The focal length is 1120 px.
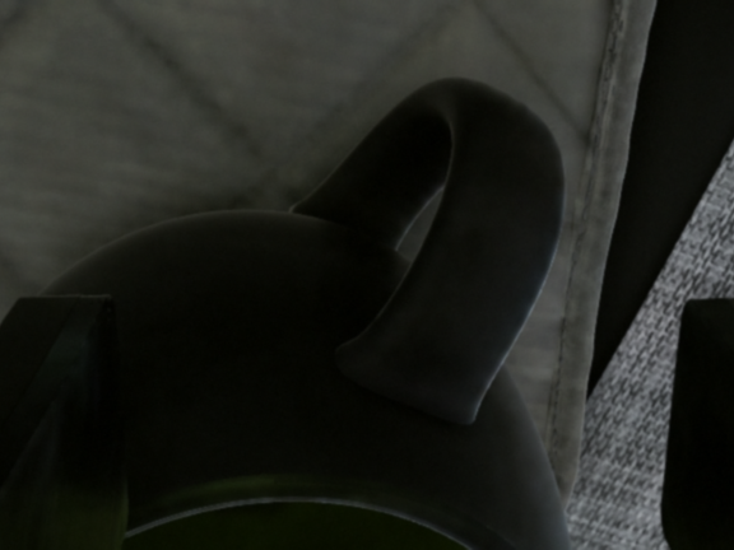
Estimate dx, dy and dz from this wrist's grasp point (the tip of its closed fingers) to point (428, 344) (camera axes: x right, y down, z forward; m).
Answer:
(0.006, -0.001, 0.054)

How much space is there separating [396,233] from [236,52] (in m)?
0.047

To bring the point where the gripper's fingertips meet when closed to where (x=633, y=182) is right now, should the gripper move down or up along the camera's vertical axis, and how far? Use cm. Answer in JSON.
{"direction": "up", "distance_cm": 3.1}

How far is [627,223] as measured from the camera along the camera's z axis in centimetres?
25.8

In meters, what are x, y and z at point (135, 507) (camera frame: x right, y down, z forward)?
(-0.027, 0.027, 0.132)

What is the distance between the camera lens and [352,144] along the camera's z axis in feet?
0.750

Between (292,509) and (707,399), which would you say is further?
(292,509)

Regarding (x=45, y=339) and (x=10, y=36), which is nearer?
(x=45, y=339)

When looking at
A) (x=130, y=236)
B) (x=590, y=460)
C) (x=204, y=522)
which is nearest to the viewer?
(x=130, y=236)

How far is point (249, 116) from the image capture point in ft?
0.735

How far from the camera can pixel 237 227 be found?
186 millimetres

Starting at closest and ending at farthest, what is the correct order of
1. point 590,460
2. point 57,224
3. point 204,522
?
point 57,224, point 204,522, point 590,460

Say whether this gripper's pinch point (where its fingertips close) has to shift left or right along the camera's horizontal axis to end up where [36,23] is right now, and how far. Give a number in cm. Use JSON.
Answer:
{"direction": "left", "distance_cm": 6.5}

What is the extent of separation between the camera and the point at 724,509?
0.078 metres

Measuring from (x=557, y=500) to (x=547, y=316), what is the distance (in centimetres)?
8.4

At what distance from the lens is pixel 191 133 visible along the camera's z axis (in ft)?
0.734

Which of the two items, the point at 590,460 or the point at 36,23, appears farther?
the point at 590,460

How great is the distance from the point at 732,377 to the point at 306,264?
0.339 ft

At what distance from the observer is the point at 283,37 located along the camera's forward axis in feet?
0.716

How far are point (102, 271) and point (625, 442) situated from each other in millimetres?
152

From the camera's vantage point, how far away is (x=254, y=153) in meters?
0.228

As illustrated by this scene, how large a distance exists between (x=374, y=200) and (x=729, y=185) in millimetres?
94

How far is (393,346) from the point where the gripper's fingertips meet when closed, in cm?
5.5

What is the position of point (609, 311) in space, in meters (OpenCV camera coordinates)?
(0.057, 0.009, 0.267)

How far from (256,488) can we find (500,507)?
1.34 inches

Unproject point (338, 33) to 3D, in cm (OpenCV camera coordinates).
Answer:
(-0.6, -4.7, 22.0)

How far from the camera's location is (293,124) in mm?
226
